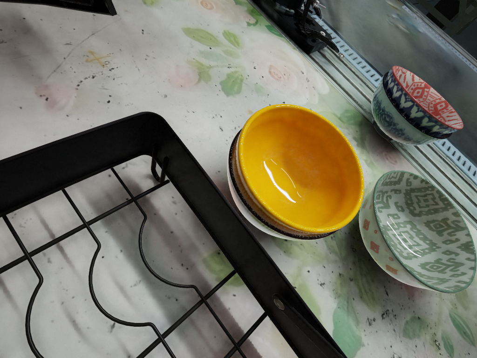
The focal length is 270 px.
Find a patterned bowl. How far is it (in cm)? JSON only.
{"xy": [441, 113], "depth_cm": 38.3}
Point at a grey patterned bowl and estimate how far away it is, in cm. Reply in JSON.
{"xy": [410, 230], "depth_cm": 30.1}
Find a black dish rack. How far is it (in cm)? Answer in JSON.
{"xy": [32, 168], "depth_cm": 15.5}
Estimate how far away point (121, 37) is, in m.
0.31
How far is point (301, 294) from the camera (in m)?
0.24
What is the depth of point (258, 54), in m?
0.39
